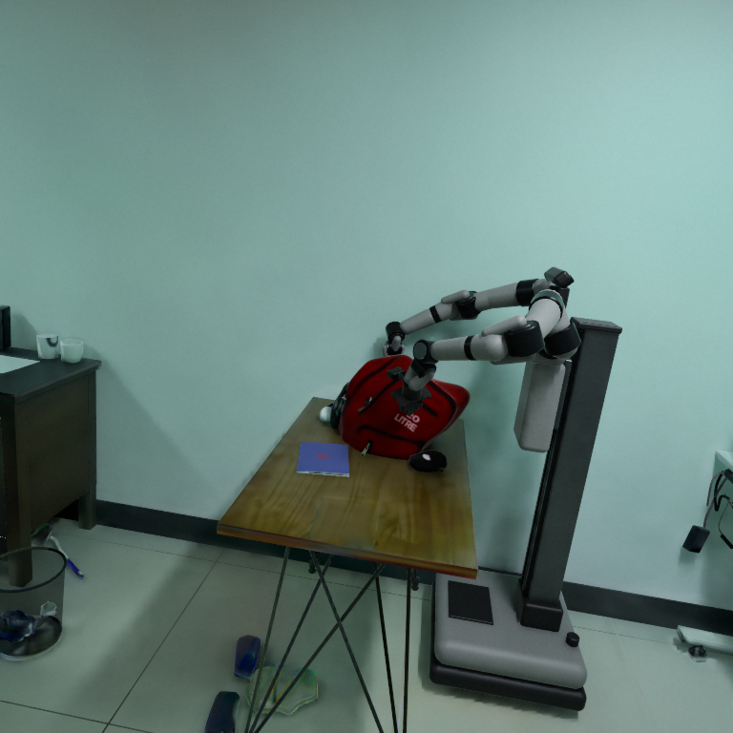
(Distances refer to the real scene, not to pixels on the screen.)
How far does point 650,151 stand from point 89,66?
6.629 feet

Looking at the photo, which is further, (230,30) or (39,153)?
(39,153)

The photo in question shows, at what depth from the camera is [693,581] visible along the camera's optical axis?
2241 millimetres

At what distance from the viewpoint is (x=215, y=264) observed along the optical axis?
2211mm

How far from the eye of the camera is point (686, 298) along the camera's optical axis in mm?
2015

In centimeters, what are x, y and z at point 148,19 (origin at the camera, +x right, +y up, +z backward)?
(-77.9, 123.9, -204.4)

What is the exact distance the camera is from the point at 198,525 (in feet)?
8.10

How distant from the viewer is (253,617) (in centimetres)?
208.0

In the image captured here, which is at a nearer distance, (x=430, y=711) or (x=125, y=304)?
(x=430, y=711)

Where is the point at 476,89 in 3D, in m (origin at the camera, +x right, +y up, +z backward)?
(0.376, 0.947, -1.955)

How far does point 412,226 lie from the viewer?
6.833 feet

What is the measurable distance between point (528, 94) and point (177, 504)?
2.11 metres

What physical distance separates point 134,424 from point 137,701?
108.2 cm

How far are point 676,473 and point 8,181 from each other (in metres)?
2.81

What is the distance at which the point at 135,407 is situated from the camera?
2.39 metres

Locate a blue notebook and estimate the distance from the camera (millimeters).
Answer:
[308,455], 1712 millimeters

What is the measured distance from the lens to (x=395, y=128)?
2.02 metres

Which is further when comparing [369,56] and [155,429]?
[155,429]

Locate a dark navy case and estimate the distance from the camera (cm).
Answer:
(229, 703), 167.1 cm
